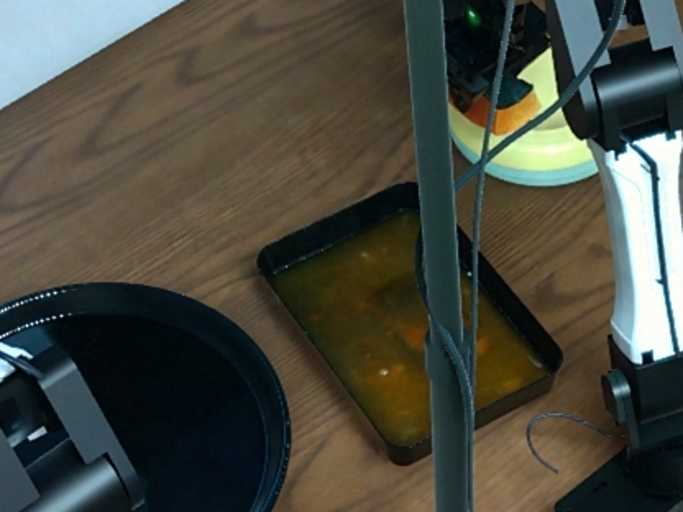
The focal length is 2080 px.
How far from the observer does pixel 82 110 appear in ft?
6.974

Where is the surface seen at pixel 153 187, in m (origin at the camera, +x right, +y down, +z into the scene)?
(-0.185, -0.067, 2.056)

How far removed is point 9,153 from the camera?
2093 mm

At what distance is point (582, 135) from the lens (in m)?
1.576

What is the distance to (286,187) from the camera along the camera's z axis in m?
2.048

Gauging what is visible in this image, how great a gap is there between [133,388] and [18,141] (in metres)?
0.338

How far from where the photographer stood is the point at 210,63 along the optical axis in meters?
2.161

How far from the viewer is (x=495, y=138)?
6.638 feet

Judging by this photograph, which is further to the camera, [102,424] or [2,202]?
[2,202]

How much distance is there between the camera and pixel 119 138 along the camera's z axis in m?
2.099

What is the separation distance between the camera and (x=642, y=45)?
61.85 inches

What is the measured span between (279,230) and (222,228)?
56 millimetres

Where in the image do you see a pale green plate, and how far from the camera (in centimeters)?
(557, 174), 202.4 centimeters

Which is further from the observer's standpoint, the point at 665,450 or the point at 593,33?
the point at 665,450

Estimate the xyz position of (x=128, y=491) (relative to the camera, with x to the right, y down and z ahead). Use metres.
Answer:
(-0.137, 0.151, 1.347)

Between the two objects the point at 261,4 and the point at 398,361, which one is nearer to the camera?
the point at 398,361

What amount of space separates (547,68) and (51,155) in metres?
0.504

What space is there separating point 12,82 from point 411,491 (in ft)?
2.051
